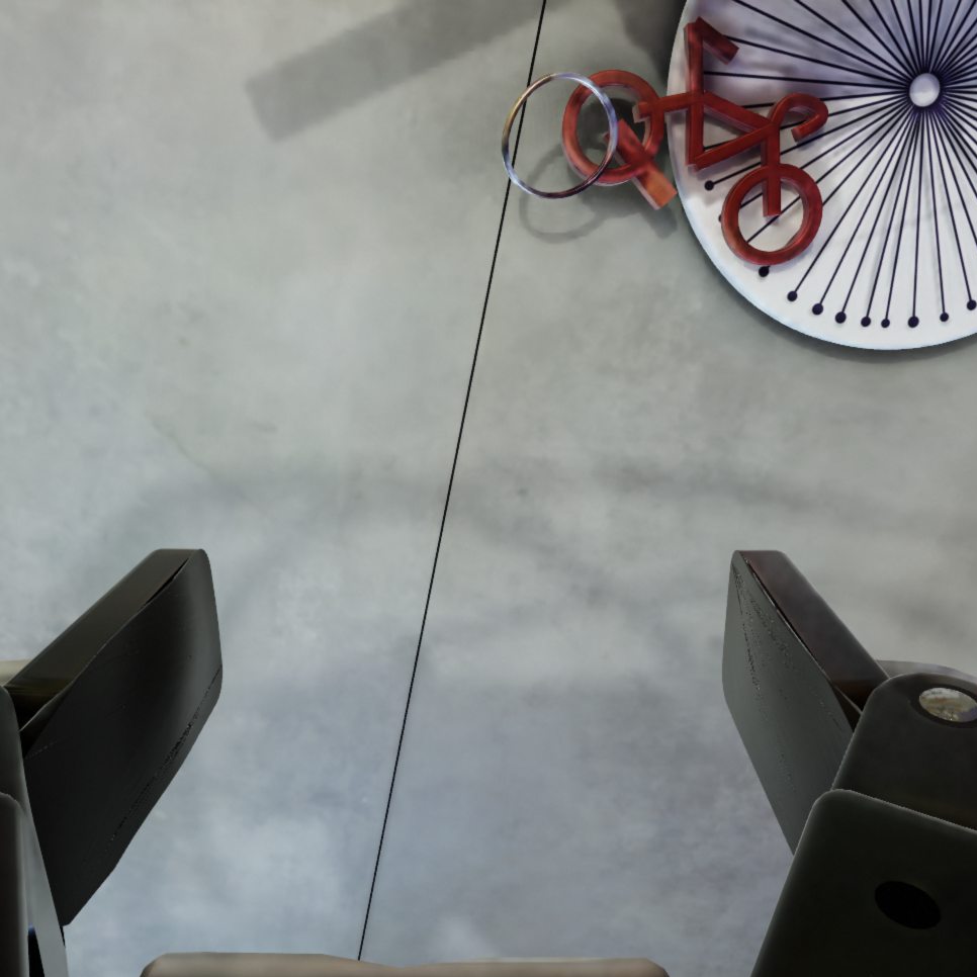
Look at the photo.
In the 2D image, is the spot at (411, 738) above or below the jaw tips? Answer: Below.
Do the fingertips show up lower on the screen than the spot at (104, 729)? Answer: No.
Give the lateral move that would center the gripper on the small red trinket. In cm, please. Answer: Right 2.9 cm.
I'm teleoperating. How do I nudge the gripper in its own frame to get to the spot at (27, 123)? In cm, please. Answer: Left 9.8 cm / up 7.0 cm / forward 8.5 cm.
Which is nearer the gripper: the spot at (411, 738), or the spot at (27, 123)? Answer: The spot at (411, 738).
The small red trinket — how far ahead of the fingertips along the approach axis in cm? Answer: 7.4 cm.
